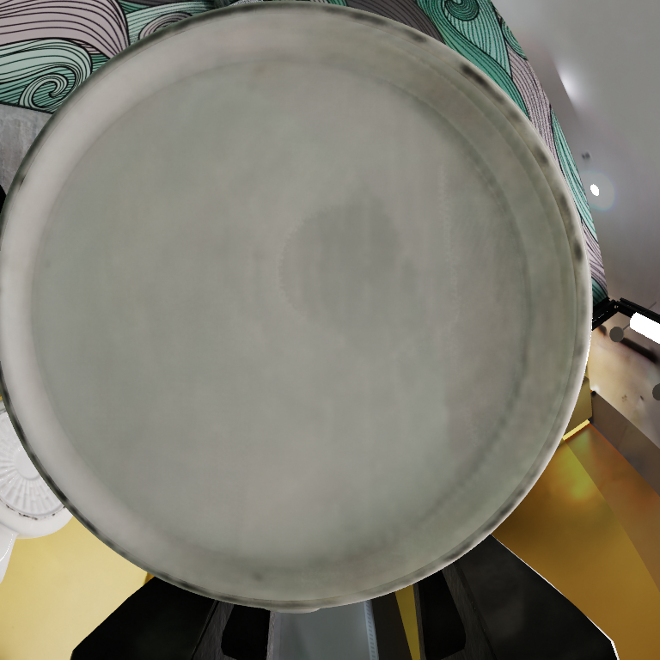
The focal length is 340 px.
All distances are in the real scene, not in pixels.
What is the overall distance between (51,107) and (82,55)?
135mm

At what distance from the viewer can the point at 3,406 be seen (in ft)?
0.47

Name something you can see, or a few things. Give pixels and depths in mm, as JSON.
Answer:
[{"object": "white mug", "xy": [249, 263], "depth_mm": 34}]

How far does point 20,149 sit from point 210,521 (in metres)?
0.59

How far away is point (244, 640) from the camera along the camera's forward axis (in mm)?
62

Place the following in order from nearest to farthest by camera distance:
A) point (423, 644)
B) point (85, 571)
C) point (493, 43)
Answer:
1. point (423, 644)
2. point (85, 571)
3. point (493, 43)

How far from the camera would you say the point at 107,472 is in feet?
0.12

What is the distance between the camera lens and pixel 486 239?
0.104ft

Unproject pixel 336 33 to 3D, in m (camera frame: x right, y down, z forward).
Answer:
(0.001, -0.030, 0.026)

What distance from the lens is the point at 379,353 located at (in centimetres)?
3.5

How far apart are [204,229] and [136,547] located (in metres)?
0.04

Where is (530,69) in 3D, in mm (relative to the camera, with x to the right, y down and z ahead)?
(462, -600, 529)

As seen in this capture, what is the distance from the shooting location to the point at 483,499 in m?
0.03

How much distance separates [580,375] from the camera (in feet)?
0.10

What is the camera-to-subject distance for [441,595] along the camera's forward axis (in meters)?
0.07

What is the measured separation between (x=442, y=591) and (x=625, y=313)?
38.70 inches

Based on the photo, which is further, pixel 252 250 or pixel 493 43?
pixel 493 43

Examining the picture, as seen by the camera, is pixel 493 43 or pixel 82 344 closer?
pixel 82 344
